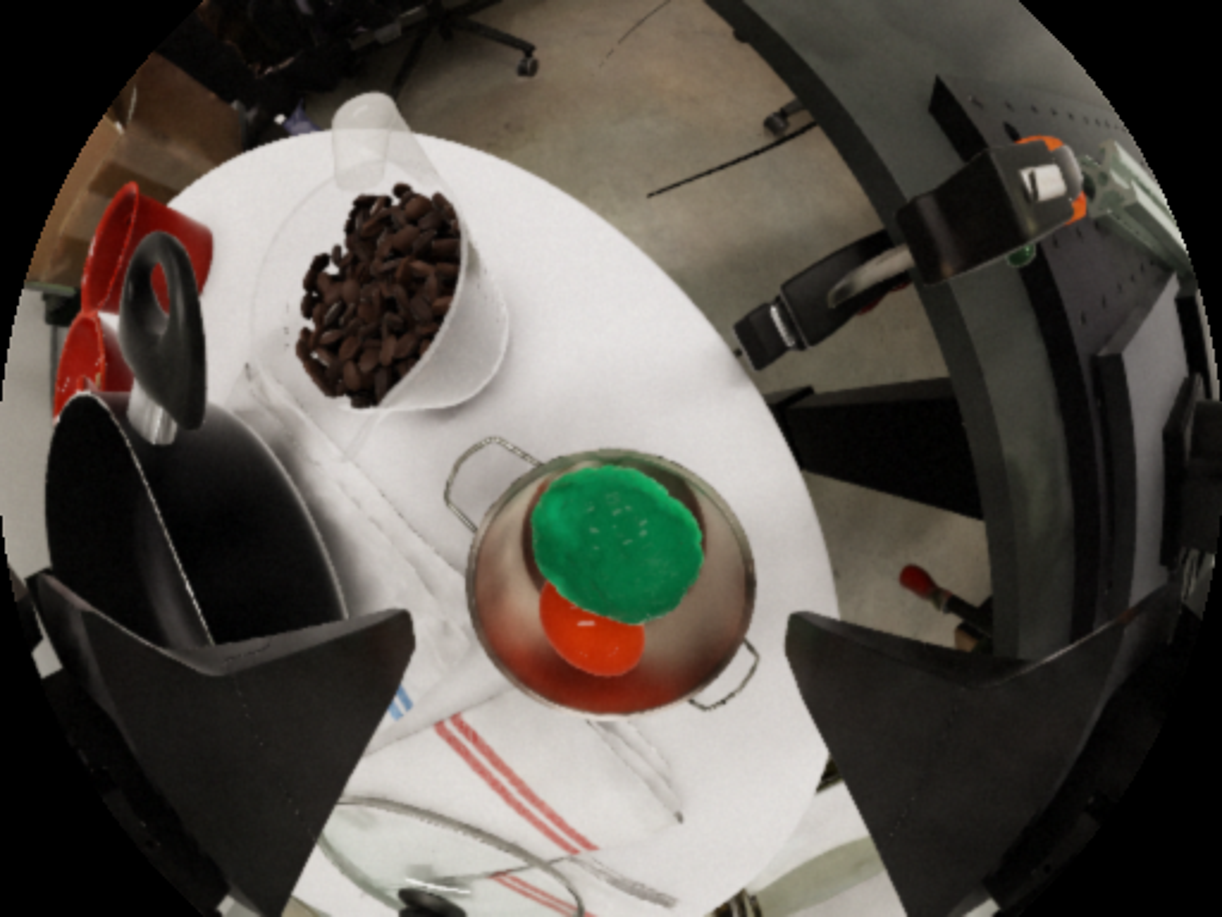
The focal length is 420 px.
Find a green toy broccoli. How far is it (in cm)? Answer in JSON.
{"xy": [638, 528], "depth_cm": 11.4}
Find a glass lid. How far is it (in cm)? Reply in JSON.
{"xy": [440, 875], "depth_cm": 17.7}
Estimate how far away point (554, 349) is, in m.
0.184
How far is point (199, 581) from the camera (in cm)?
8.6
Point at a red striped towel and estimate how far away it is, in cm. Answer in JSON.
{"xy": [578, 789], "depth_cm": 19.6}
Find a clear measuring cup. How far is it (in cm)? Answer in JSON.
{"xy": [361, 163], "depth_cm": 9.3}
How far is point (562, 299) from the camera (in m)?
0.182
